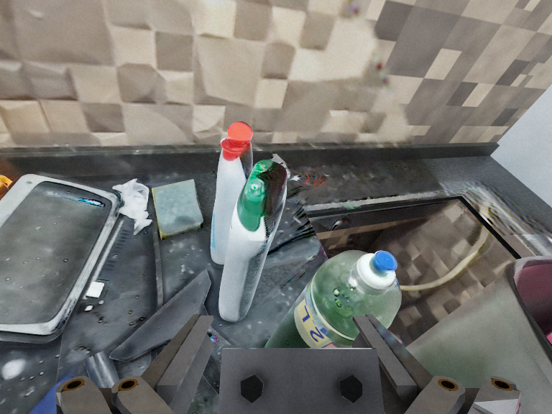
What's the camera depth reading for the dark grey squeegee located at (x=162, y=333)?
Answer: Roughly 15 inches.
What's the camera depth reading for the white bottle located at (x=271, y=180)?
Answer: Roughly 10 inches.
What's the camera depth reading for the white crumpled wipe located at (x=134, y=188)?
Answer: Roughly 22 inches.
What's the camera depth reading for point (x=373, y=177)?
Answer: Roughly 30 inches.
